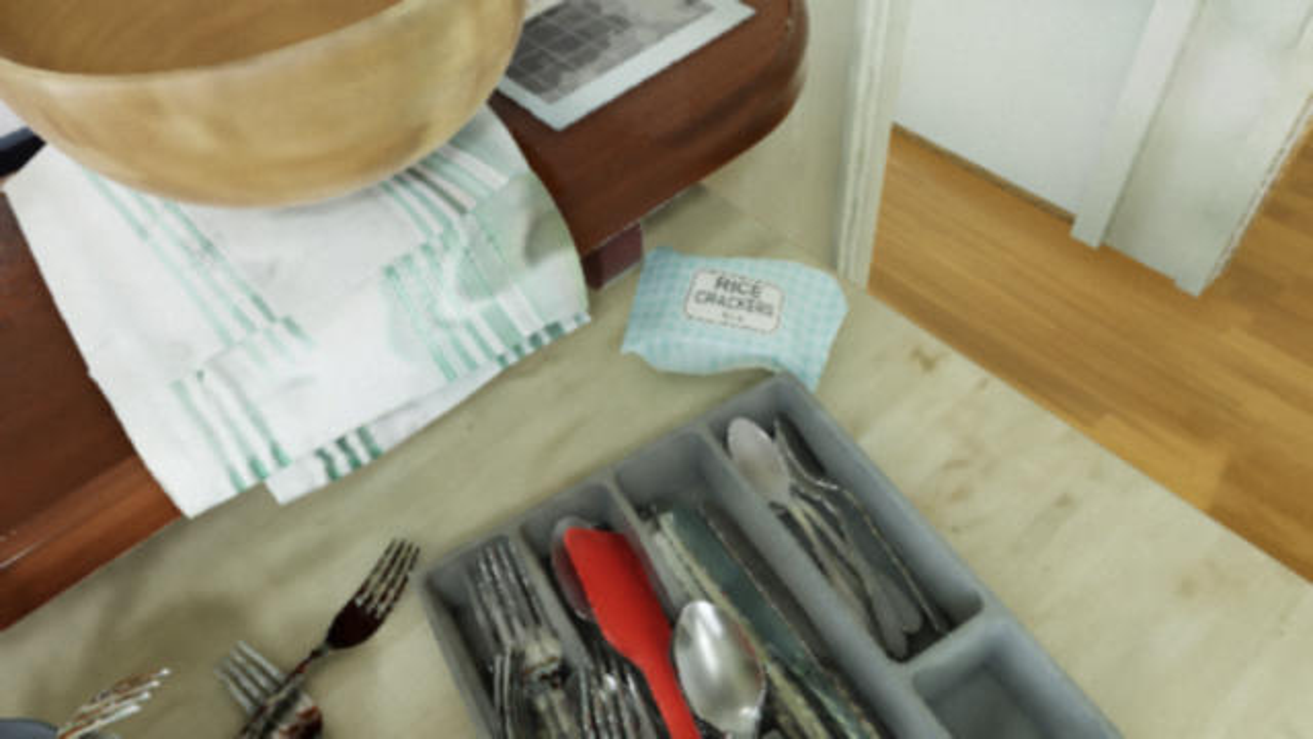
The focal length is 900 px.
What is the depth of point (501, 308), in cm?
46.8
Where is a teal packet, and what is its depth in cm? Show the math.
Position in the image: (778, 310)
Endpoints: (634, 302), (836, 332)
Size in pixels = √((836 − 634)² + (332 − 302)²) = 204 px
Actual size ≈ 13.6 cm
Depth = focal length × actual size ÷ size in pixels = 900 × 13.6 ÷ 204 = 60.0 cm
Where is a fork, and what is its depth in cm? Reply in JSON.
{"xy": [544, 664], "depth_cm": 47.6}
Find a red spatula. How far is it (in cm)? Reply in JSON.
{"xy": [641, 629], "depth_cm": 47.3}
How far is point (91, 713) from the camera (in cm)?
30.9
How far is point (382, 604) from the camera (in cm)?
53.0
